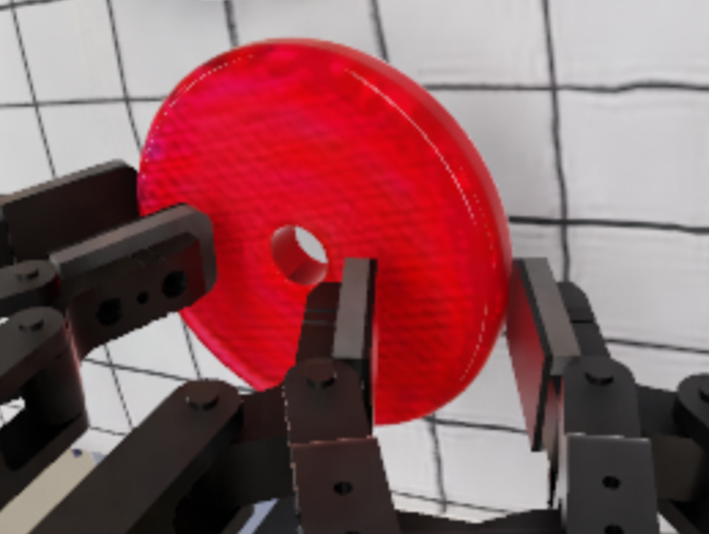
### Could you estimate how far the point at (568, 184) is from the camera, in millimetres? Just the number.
229

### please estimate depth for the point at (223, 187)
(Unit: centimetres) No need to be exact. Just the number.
20

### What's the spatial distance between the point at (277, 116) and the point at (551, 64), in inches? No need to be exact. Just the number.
3

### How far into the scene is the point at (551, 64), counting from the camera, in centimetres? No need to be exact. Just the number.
21

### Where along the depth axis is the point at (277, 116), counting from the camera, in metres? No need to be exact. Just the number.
0.18

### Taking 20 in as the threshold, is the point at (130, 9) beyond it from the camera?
No.

